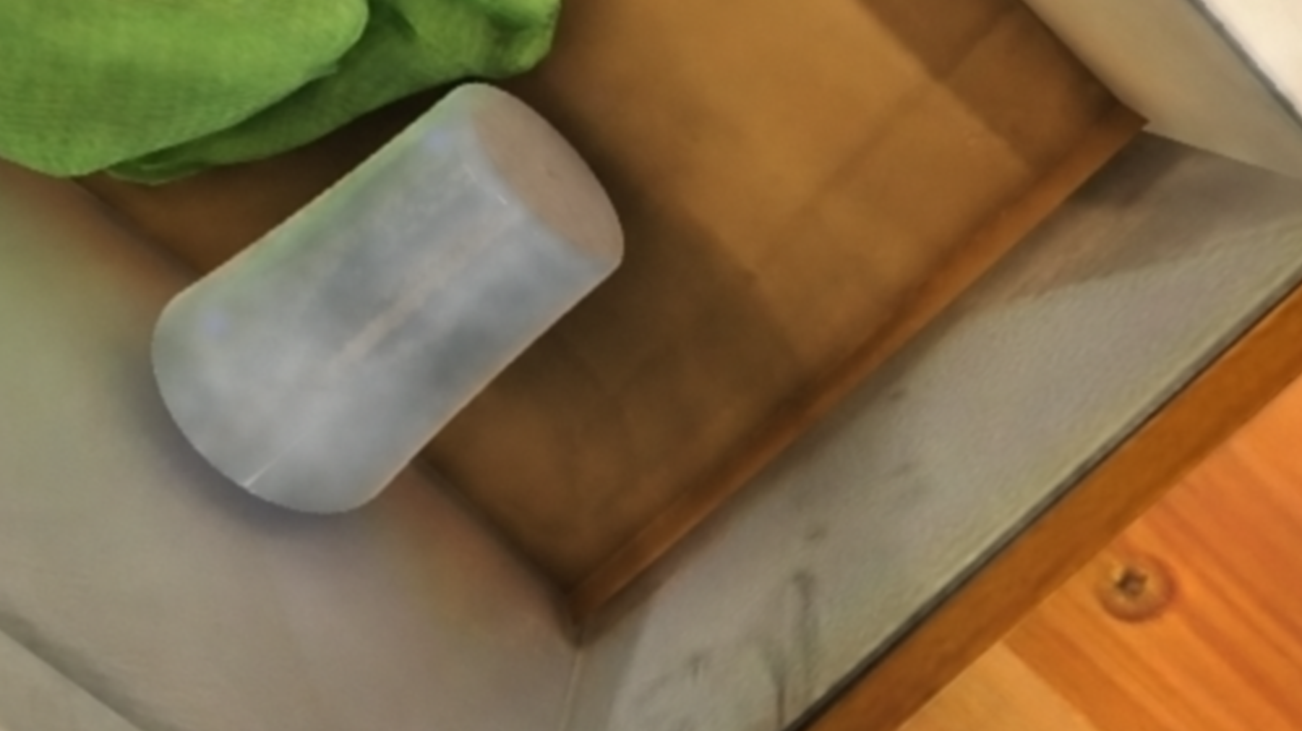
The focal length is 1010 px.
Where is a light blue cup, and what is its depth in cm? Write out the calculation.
Pixel: (348, 392)
Opposite edges: (207, 459), (556, 130)
Apparent size = √((556 − 207)² + (459 − 130)²) = 480 px
Real size ≈ 7.6 cm
Depth = focal length × real size / apparent size = 1010 × 7.6 / 480 = 16.0 cm
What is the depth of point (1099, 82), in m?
0.17
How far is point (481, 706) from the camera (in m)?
0.17
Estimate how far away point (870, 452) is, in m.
0.17
